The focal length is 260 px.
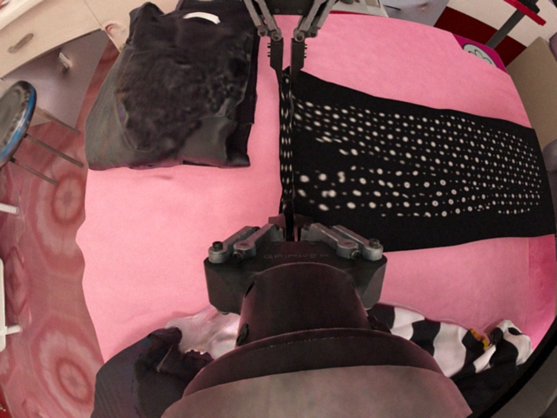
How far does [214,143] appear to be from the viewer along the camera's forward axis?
0.28 metres

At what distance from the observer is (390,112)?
0.32 m

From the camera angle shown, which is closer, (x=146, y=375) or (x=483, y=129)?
(x=146, y=375)

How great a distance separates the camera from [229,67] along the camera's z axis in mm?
303

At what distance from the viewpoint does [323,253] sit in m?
0.13

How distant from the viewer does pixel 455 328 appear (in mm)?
258

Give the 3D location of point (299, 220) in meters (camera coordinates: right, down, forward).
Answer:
(0.016, 0.008, 0.192)

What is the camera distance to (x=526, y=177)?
30.9 cm

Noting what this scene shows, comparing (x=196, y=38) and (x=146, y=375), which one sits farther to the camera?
(x=196, y=38)

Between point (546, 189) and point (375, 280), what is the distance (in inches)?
20.61

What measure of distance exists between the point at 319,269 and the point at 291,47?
21.3cm

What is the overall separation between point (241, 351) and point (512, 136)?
1.780ft

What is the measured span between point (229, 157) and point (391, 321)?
27.4 cm

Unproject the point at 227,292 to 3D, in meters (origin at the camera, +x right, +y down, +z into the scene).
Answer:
(-0.023, 0.038, 0.110)

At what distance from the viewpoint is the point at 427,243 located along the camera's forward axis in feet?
0.94

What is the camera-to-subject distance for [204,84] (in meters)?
0.28

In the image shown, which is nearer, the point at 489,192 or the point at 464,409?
the point at 464,409
